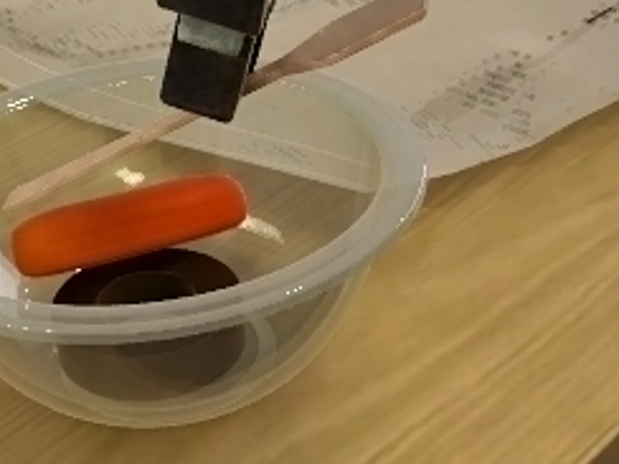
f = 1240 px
**Question:** I'd like to know the distance between the surface at (561, 282) and the orange-red capsule located at (183, 209).
**Answer:** 5.5 inches

**Question:** Please identify which of the orange-red capsule located at (183, 209) and the surface at (511, 211) is nearest the camera.
**Answer:** The orange-red capsule located at (183, 209)

**Question:** what depth is the surface at (493, 178) at
**Answer:** 20.9 inches

